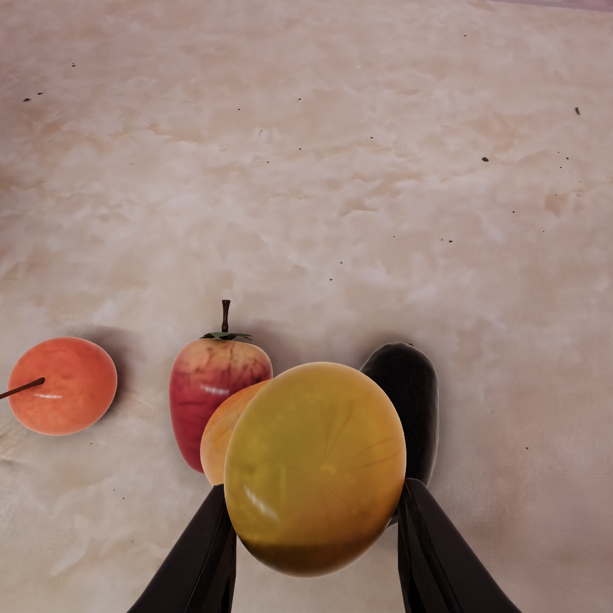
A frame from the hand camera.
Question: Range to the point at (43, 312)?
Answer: approx. 254 millimetres

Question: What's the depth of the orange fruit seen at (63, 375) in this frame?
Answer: approx. 195 millimetres

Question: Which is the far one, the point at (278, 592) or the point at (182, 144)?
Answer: the point at (182, 144)

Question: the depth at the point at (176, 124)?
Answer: approx. 323 millimetres

